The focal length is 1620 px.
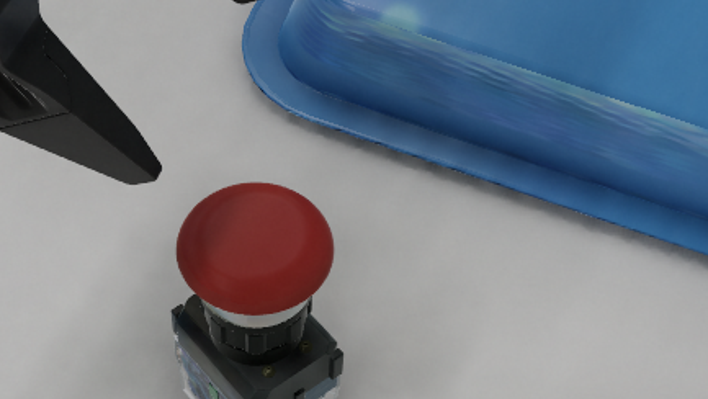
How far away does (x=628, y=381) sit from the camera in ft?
1.55

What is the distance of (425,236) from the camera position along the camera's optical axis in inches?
19.75

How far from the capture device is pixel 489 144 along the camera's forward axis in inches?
20.39

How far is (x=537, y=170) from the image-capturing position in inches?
20.24

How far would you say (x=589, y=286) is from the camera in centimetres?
49.3

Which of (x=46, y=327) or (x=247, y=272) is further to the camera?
(x=46, y=327)

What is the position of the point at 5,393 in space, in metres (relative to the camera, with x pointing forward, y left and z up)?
(0.462, 0.100, -0.056)

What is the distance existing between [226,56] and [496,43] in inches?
3.77

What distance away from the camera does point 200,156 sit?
0.52 meters

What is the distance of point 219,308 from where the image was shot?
1.290ft

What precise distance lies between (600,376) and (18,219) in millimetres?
183

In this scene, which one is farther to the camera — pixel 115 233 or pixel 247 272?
pixel 115 233

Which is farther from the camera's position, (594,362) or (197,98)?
(197,98)

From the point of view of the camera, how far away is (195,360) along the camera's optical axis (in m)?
0.44

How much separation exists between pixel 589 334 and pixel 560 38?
0.304ft

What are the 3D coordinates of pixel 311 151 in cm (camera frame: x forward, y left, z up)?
(52.0, 1.4, 1.5)

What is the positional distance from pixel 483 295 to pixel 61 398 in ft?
0.42
